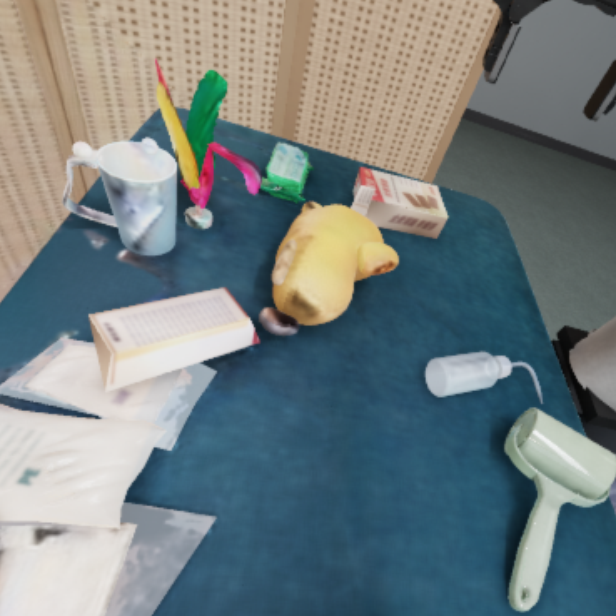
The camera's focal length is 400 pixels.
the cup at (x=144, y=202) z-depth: 493 mm.
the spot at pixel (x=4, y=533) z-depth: 308 mm.
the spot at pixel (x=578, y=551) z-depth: 355 mm.
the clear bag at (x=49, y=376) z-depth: 402 mm.
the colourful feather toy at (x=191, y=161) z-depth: 556 mm.
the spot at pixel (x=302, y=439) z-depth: 402 mm.
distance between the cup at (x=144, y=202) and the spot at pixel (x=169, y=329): 165 mm.
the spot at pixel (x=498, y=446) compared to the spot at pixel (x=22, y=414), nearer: The spot at pixel (x=22, y=414).
